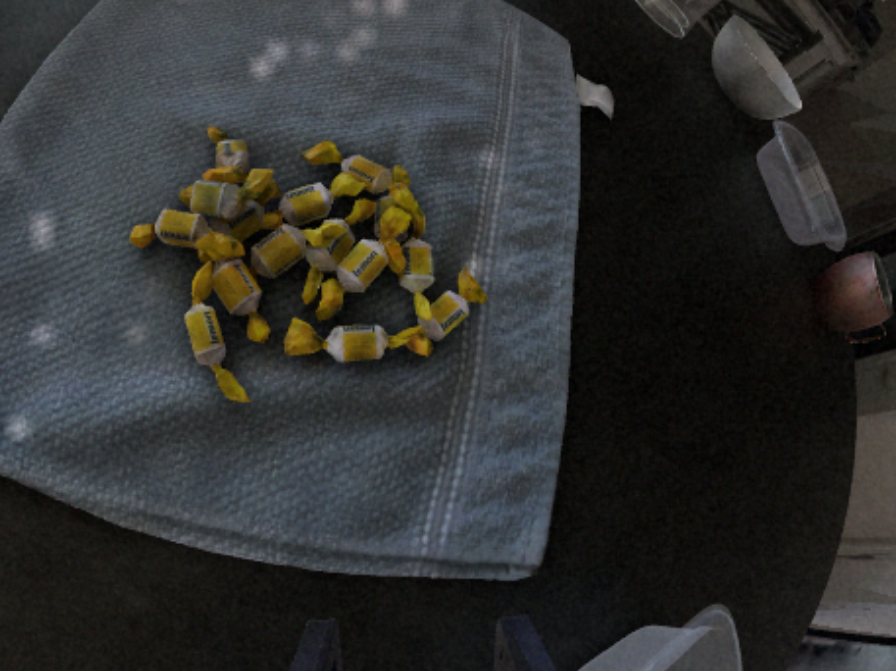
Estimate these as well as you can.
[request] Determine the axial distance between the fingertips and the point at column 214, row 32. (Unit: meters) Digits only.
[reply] 0.112
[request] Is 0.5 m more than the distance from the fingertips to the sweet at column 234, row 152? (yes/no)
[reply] Yes.
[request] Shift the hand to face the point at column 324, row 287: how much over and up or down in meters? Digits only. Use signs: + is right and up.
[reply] (-0.037, 0.101)
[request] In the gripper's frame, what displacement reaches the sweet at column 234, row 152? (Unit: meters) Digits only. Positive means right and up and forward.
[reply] (-0.078, 0.160, 0.082)
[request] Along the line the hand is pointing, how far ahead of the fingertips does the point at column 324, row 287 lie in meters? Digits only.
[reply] 0.096
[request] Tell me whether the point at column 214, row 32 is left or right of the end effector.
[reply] left
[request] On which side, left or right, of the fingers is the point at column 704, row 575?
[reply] right
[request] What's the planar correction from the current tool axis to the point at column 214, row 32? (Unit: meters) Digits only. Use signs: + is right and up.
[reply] (-0.116, 0.262)
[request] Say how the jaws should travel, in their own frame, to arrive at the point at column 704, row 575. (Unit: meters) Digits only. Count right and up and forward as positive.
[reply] (0.215, -0.088, 0.169)
